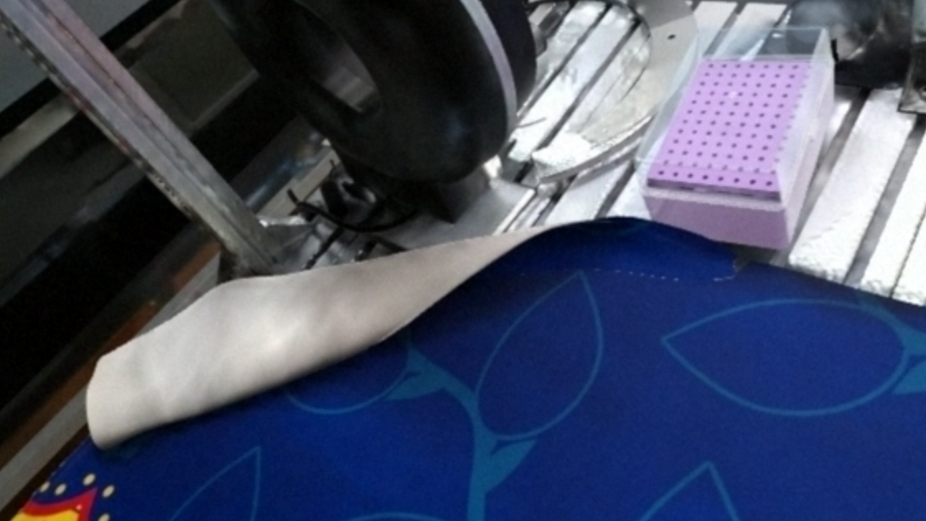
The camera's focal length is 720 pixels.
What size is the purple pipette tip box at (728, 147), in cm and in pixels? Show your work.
Actual size: about 13.8 cm
Endpoints: (701, 233), (767, 25)
Size in the image = sqrt((767 - 701)^2 + (233 - 25)^2) = 218 px
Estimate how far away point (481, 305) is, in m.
0.46
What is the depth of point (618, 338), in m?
0.41
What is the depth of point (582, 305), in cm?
43.4
